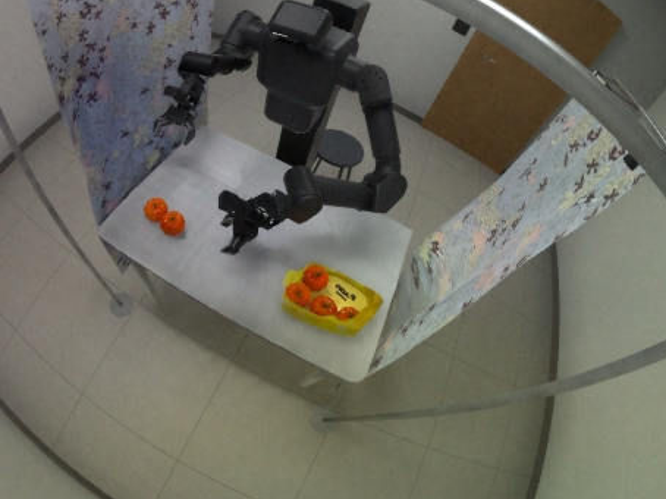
(1) Tell me how far into the scene the orange pumpkin at (323, 303) sits, measured from the camera.
A) 0.96 metres
B) 0.47 metres
C) 1.97 metres
Solution: A
(2) At what distance from the camera does pixel (16, 285) appear?
A) 0.74 metres
B) 1.27 metres
C) 2.20 metres
D) 3.80 metres
Solution: B
(3) How far does the camera sit from the yellow bag at (345, 288)?
A) 0.18 metres
B) 0.59 metres
C) 0.33 metres
D) 1.08 metres
Solution: D
(4) Estimate the camera's range to pixel (132, 388).
A) 0.70 metres
B) 1.29 metres
Solution: B
